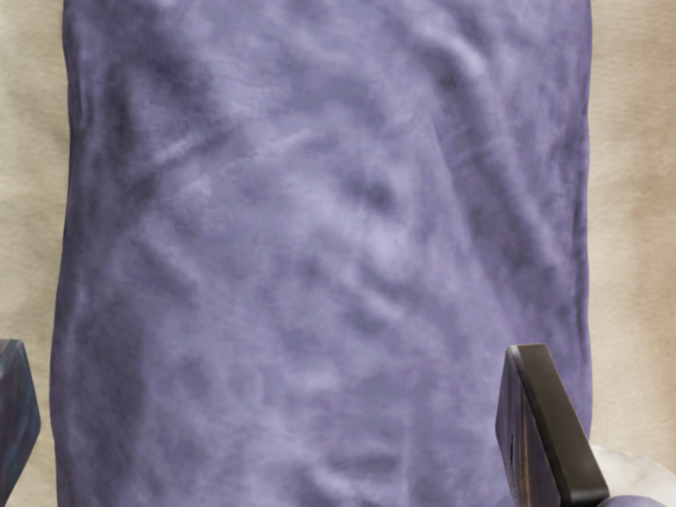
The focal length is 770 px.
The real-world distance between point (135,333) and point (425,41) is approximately 12 centimeters.
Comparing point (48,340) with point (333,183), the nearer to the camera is point (333,183).
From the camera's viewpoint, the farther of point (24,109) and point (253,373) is point (24,109).
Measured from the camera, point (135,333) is 22 centimeters away.
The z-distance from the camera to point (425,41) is 21 centimeters.
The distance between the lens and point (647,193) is 34 centimeters.
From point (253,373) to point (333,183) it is 5 centimeters.
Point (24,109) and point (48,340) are 10 centimeters apart.
